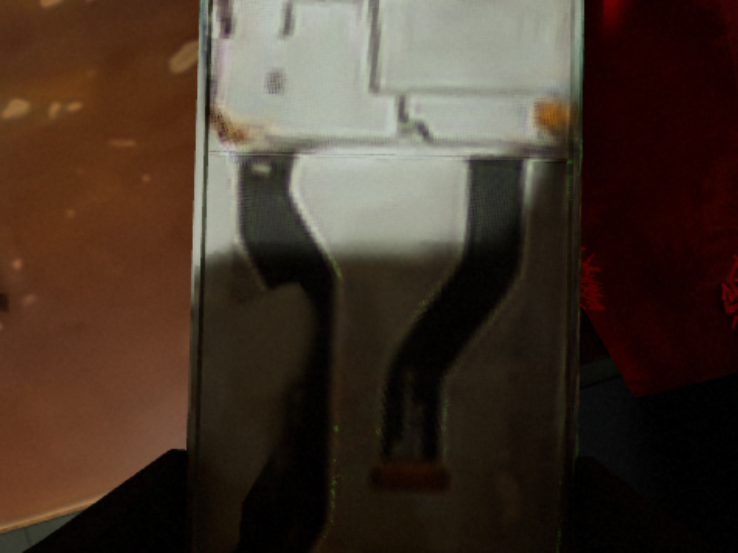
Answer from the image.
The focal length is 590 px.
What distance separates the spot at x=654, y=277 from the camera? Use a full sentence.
The camera is separated from the spot at x=654, y=277 by 6.0 inches.

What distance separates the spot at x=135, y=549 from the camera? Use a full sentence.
The camera is separated from the spot at x=135, y=549 by 3.4 inches.

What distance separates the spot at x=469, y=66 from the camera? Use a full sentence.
The camera is separated from the spot at x=469, y=66 by 4.2 inches.

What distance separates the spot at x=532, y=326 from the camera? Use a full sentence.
The camera is separated from the spot at x=532, y=326 by 4.2 inches.

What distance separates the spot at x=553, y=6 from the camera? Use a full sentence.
The camera is separated from the spot at x=553, y=6 by 4.2 inches.

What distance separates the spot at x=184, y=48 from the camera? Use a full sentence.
The camera is separated from the spot at x=184, y=48 by 6.8 inches.

